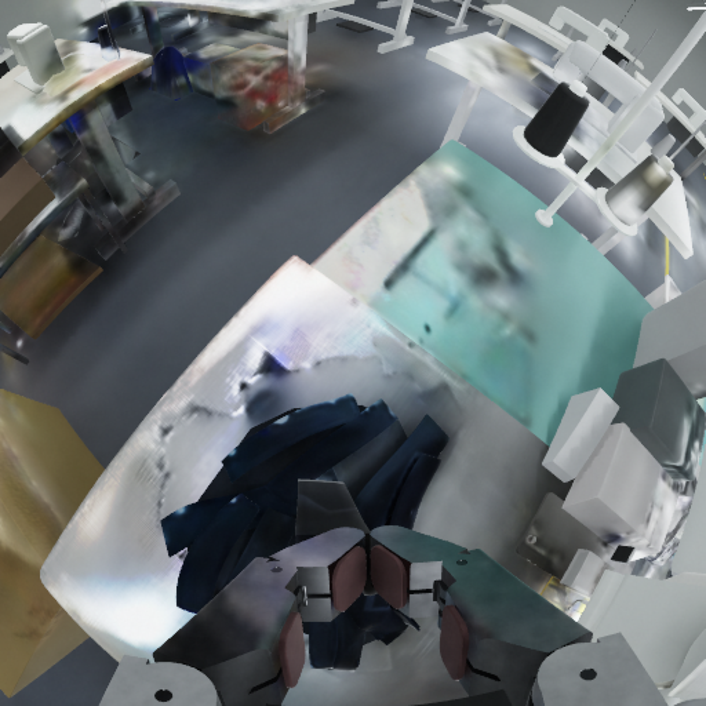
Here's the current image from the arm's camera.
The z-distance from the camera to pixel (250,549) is 0.297m.
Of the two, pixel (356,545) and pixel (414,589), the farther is pixel (356,545).
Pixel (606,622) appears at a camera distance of 0.171m.
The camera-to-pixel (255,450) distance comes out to 0.322m.
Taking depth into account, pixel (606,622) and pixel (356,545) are 0.245m apart.
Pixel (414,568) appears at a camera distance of 0.132m.
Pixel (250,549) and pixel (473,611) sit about 0.274m from each other.
